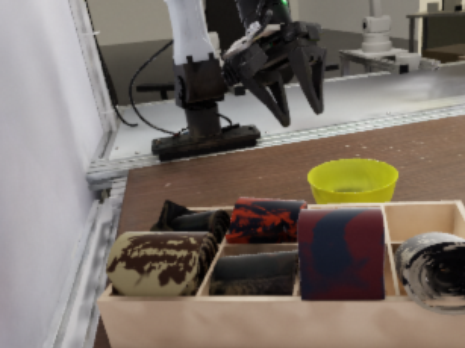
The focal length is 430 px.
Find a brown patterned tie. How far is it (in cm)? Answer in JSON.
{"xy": [132, 253], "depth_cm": 33.9}
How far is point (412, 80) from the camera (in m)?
1.267
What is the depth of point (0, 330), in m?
0.370
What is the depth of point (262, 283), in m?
0.339
